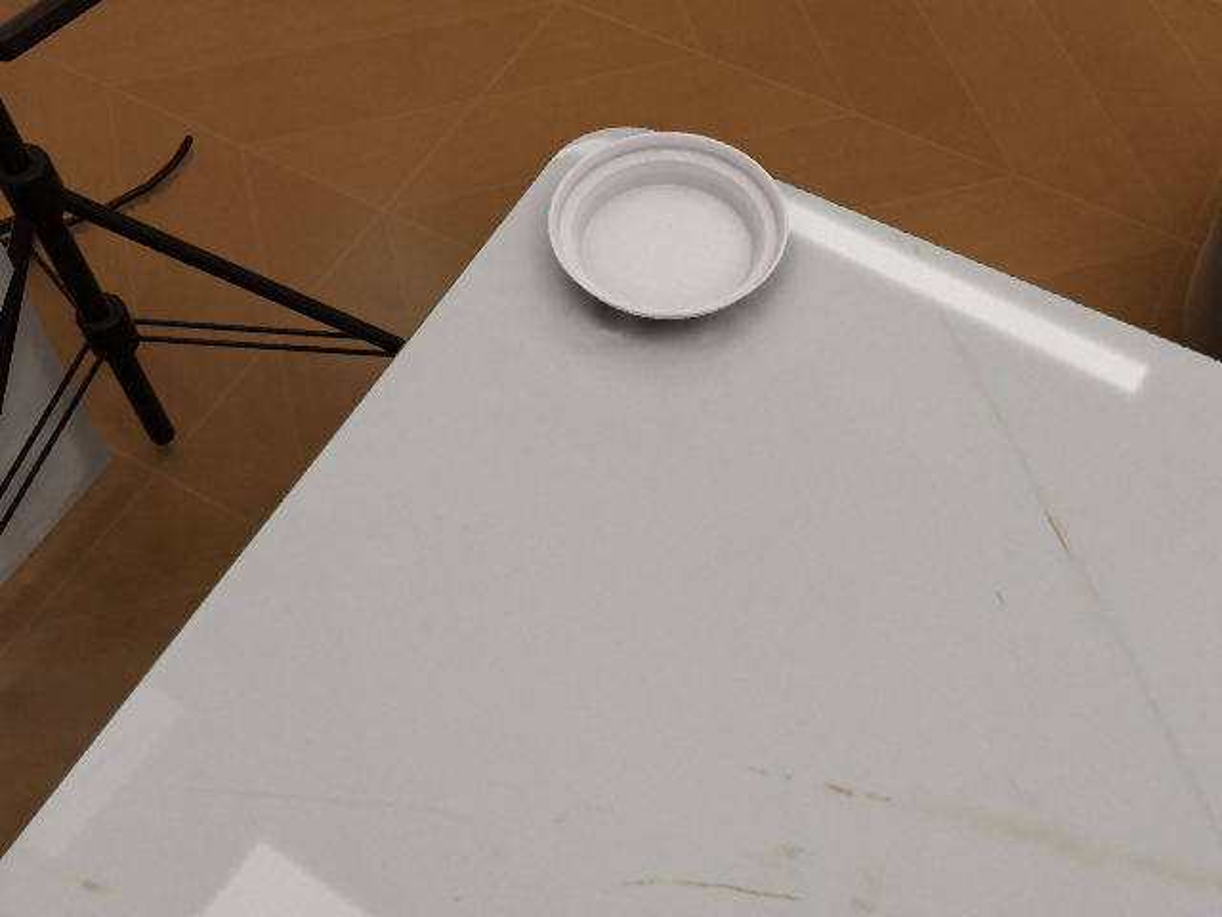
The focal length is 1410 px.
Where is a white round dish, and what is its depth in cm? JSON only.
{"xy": [694, 207], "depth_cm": 56.8}
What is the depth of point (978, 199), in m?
1.571
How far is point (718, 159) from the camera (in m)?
0.566
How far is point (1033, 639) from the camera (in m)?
0.469
